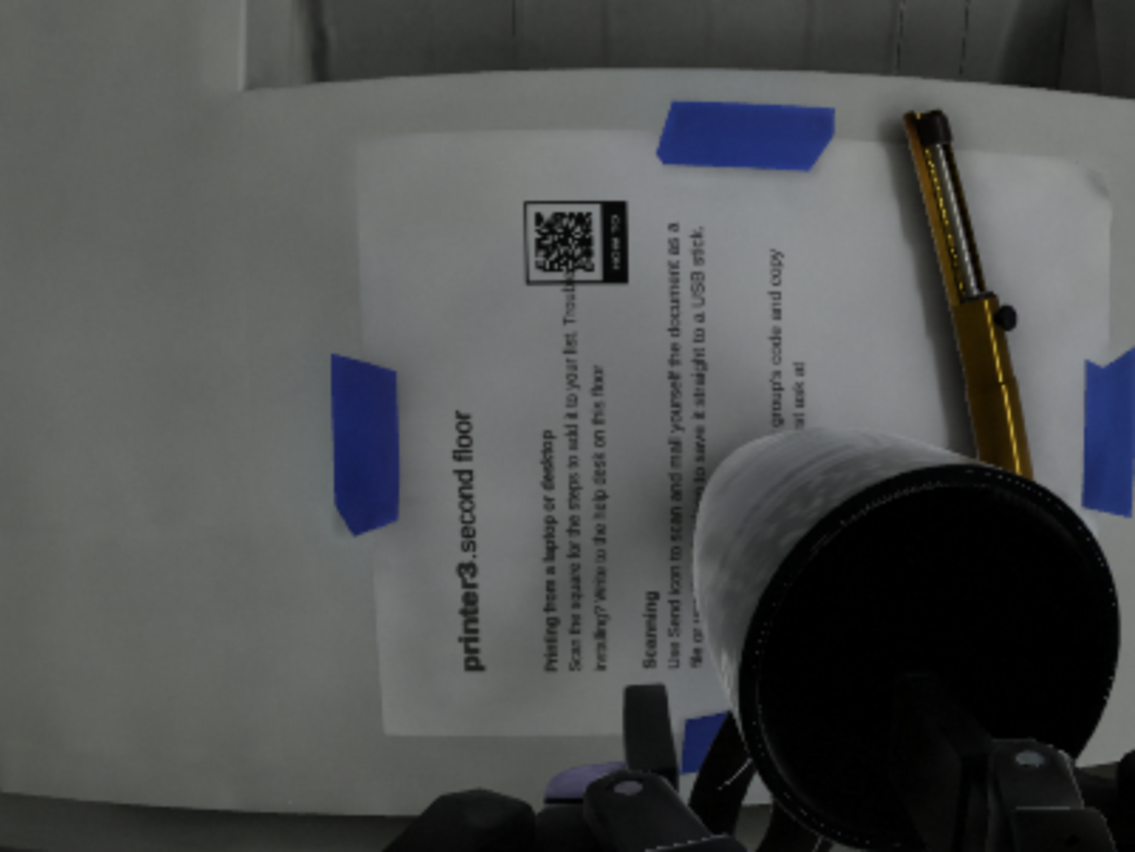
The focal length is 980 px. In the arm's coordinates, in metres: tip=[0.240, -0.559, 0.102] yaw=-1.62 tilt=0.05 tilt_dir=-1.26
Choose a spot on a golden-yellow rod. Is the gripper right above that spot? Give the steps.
Golden-yellow rod: at (935, 159)
Going straight down, the gripper lands at: (758, 690)
Offset right in the picture ~ 0.097 m
Offset up in the picture ~ 0.129 m
Picture right, in the arm's axes = (cos(yaw), sin(yaw)) = (cos(-1.62), sin(-1.62)) = (-0.049, -0.999)
Picture up, in the arm's axes = (-sin(yaw), cos(yaw)) = (0.999, -0.049)
Move = offset right * picture right + offset up * picture up = 0.097 * (-0.049, -0.999) + 0.129 * (0.999, -0.049) = (0.124, -0.103) m
Target = tip + move = (0.240, -0.559) + (0.124, -0.103) = (0.364, -0.662) m
Distance to move = sqrt(0.124**2 + (-0.103)**2) = 0.161 m
Lined up (within 0.02 m)? 0.161 >= 0.02, so no
